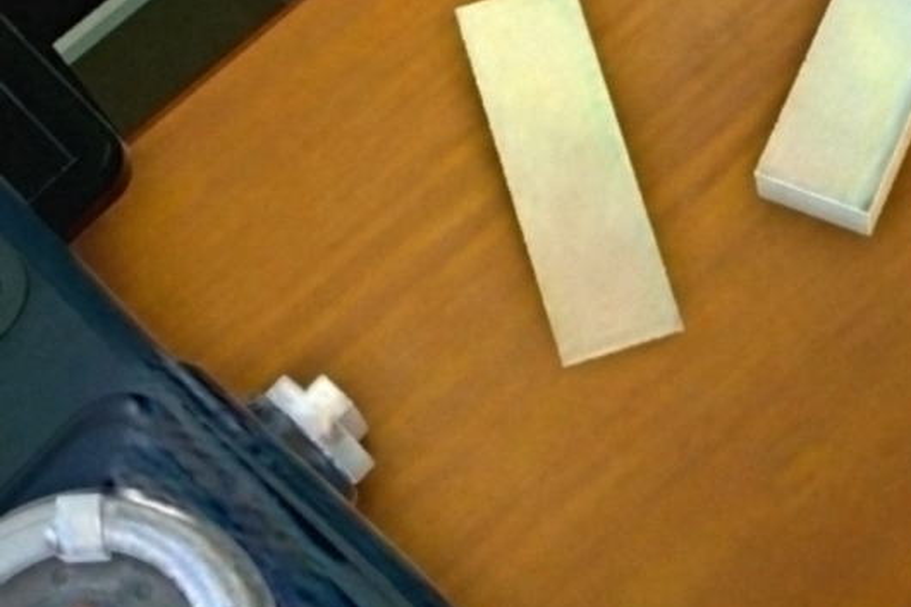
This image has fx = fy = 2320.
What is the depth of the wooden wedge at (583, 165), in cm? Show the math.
True size ≈ 3.0 cm
Edges: (509, 189), (627, 151)
Size in pixels = √((627 - 509)² + (189 - 151)²) = 124 px
Depth = focal length · true size / size in pixels = 2320 · 3.0 / 124 = 56.1 cm
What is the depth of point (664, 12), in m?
0.589
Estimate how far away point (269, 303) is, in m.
0.570
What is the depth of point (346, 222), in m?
0.576
